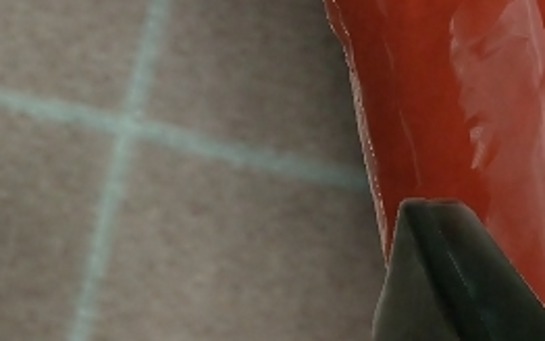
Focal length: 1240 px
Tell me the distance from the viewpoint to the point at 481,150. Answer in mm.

147 millimeters

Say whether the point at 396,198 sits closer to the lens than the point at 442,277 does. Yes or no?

no

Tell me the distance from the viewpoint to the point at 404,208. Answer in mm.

103 millimeters

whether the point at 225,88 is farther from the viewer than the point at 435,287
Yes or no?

yes

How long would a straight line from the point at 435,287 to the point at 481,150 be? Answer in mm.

55 millimeters

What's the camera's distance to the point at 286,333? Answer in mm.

173 millimeters

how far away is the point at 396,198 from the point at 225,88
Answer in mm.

38 millimeters

